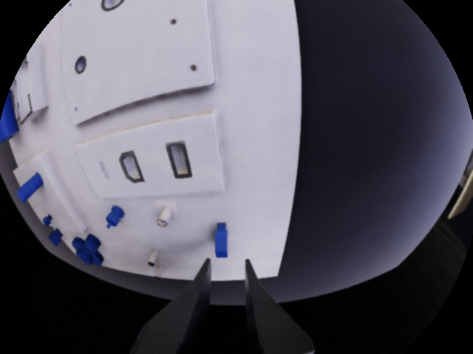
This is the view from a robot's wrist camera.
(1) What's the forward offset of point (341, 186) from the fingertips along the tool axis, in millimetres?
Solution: Approx. 24mm.
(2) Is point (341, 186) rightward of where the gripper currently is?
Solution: Yes
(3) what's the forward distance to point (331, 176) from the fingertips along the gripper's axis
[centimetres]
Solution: Around 1.9cm to go.
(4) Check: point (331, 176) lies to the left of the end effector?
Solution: No
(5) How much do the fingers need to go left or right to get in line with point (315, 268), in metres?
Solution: Around 0.125m to the right.
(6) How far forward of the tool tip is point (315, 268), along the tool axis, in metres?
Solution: 0.085m or so.
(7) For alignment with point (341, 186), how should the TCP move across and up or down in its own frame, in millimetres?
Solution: It's 100mm to the right and 54mm up.
